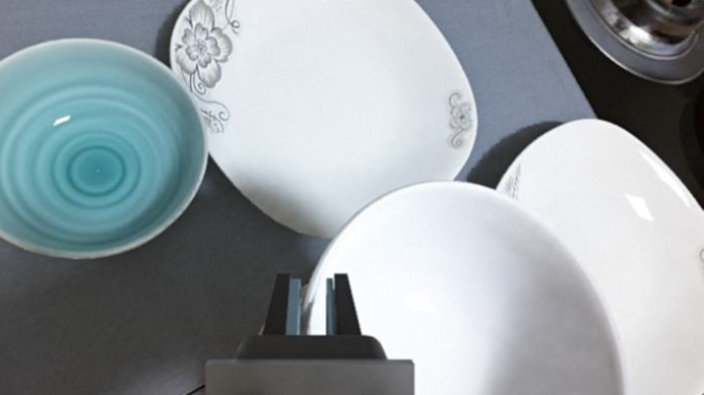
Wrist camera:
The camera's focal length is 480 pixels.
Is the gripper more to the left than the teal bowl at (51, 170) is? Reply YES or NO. NO
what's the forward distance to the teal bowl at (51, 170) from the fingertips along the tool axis 5.3 inches
